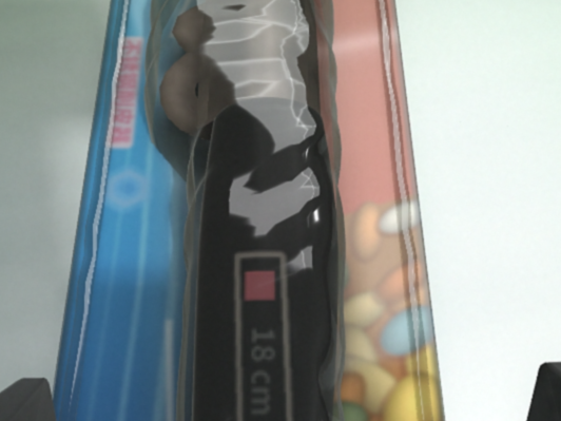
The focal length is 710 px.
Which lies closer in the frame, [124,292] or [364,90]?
[124,292]

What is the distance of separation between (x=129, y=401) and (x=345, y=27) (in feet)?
0.349

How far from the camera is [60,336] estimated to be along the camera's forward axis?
141 millimetres

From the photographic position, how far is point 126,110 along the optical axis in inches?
6.65

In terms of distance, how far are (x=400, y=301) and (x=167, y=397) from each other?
0.050 metres

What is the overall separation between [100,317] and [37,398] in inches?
2.69

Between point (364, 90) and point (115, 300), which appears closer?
point (115, 300)

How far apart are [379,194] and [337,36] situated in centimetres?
4.7

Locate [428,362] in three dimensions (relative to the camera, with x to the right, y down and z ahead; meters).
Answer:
(0.029, 0.030, 0.139)

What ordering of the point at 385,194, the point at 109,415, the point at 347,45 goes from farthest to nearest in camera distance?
1. the point at 347,45
2. the point at 385,194
3. the point at 109,415

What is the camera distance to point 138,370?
13.7cm

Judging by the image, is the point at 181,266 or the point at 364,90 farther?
the point at 364,90

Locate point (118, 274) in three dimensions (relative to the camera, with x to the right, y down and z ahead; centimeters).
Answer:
(-3.4, 1.3, 14.7)

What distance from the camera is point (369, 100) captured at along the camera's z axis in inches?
6.76

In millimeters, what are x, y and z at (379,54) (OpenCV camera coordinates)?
(25, -39, 179)

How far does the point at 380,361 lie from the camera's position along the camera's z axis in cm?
13.9

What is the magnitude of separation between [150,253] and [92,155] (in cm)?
2.9

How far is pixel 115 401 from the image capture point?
0.441 ft

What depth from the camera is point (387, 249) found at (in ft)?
0.498

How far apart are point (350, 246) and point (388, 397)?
0.107 feet

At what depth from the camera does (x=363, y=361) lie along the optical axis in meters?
0.139

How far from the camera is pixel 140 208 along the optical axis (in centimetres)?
15.6

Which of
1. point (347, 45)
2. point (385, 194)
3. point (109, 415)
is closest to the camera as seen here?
point (109, 415)
